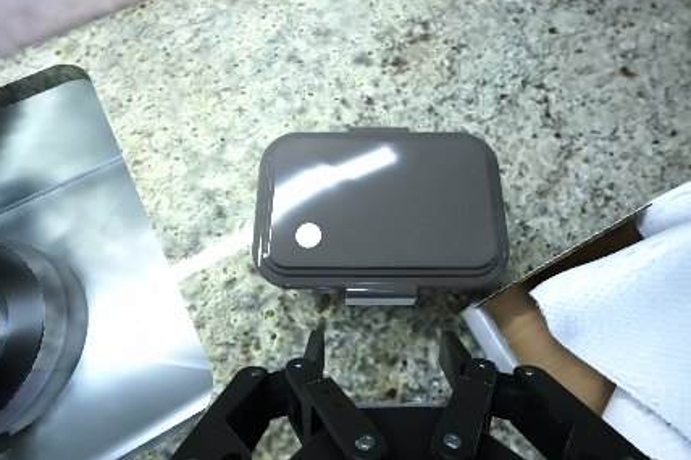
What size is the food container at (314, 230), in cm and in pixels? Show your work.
Actual span ≈ 18.1 cm
Edges: (255, 215), (505, 215)
Span in pixels = 505 - 255 = 250 px
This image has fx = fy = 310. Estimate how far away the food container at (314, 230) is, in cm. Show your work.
Distance from the camera = focal length × actual span / span in pixels = 310 × 18.1 / 250 = 22.4 cm
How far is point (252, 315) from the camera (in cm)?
27.1
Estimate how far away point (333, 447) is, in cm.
9.7
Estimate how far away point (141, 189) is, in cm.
30.1
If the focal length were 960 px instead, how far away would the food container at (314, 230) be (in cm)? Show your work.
Distance from the camera = focal length × actual span / span in pixels = 960 × 18.1 / 250 = 69.5 cm
